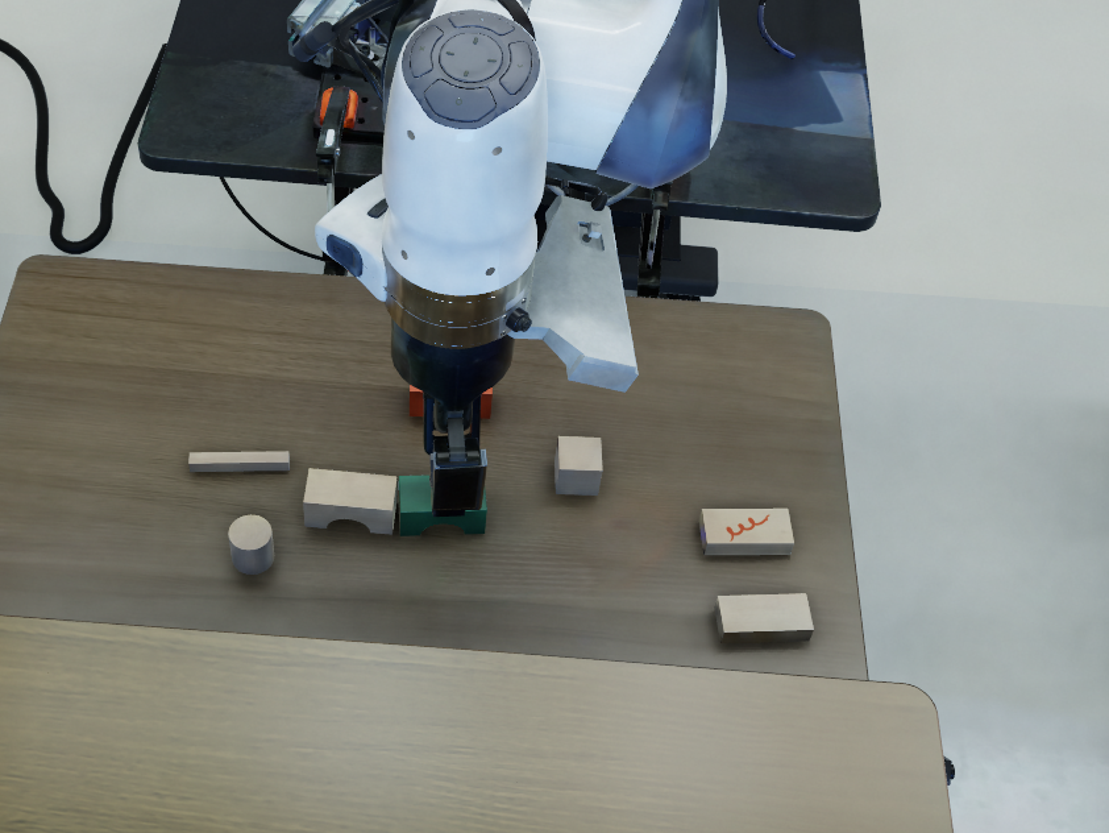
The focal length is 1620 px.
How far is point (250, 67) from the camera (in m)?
1.383
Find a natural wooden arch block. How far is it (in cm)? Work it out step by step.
Location: (373, 494)
Opposite edges: (304, 497), (396, 505)
Size in pixels = √((396 − 304)² + (505 − 497)²) = 92 px
Real size ≈ 6.3 cm
Depth = focal length × real size / size in pixels = 1620 × 6.3 / 92 = 110.9 cm
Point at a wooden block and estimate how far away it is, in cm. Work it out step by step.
Location: (735, 612)
Opposite edges: (716, 619), (811, 617)
Size in pixels = √((811 − 716)² + (619 − 617)²) = 95 px
Real size ≈ 6.2 cm
Depth = focal length × real size / size in pixels = 1620 × 6.2 / 95 = 105.7 cm
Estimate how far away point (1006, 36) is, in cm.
255.7
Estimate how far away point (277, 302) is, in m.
1.249
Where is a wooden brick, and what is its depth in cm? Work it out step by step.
Location: (763, 533)
Opposite edges: (700, 531), (792, 531)
Size in pixels = 792 − 700 = 92 px
Real size ≈ 6.2 cm
Depth = focal length × real size / size in pixels = 1620 × 6.2 / 92 = 109.2 cm
